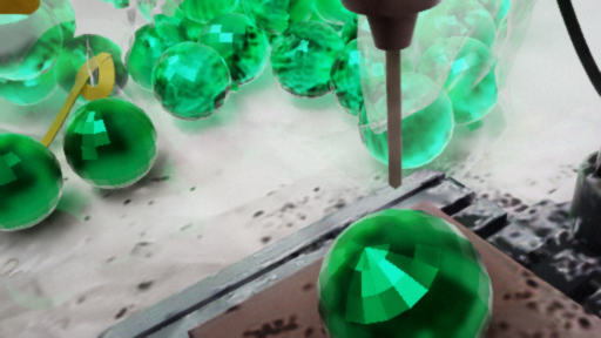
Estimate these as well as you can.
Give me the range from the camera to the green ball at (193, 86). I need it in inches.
about 13.7 in

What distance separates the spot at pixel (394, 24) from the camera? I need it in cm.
about 11.5 cm

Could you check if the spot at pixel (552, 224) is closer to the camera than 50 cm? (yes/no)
yes

